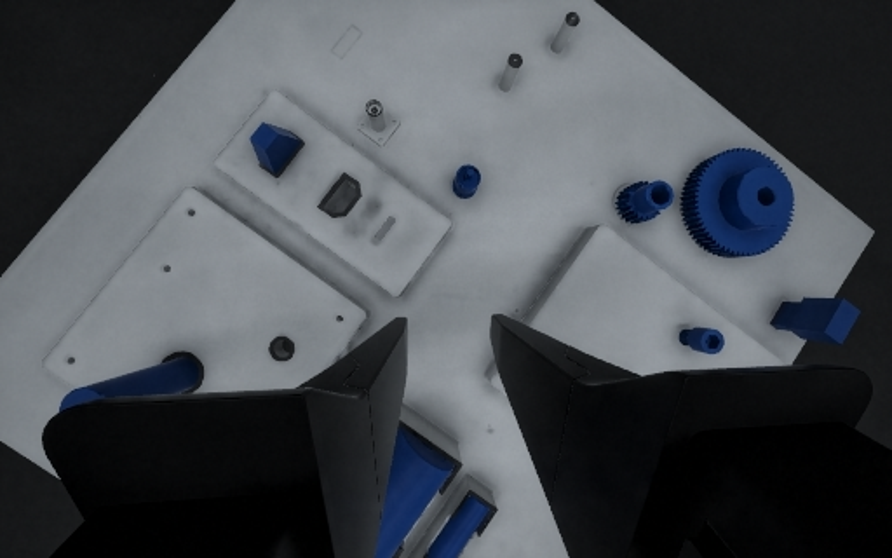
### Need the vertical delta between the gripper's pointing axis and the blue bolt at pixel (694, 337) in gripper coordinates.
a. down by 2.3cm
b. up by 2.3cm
a

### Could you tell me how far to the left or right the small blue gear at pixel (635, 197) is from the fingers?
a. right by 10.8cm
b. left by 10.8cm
a

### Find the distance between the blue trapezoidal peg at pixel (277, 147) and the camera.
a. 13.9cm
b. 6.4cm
a

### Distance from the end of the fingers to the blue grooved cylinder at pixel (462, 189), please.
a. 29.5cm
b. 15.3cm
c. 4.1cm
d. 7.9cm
d

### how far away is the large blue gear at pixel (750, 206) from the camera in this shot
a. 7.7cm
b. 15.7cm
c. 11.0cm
b

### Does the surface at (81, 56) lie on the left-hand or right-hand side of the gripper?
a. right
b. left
b

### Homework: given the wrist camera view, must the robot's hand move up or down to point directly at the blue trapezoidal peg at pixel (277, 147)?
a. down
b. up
b

